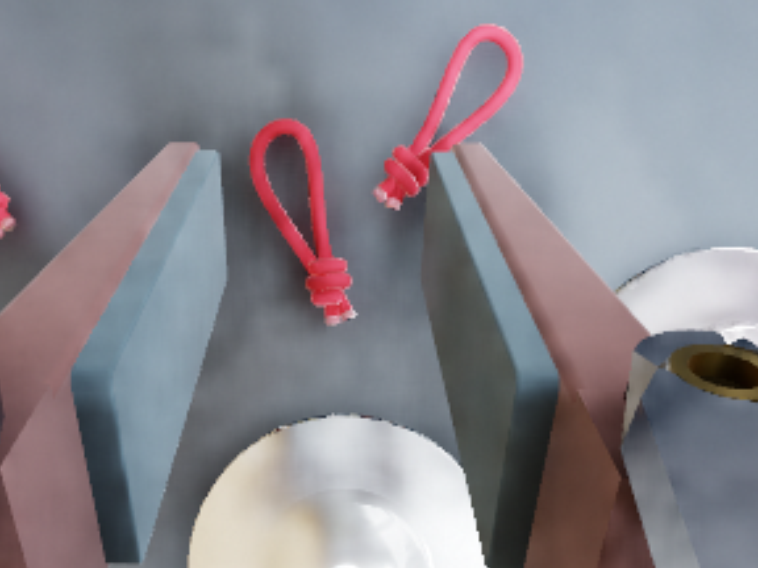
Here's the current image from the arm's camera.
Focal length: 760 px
<question>What is the separation between the fingertips and the surface at (601, 93) (centimeters)? Round it. Don't use digits.</question>
<answer>Five centimetres</answer>
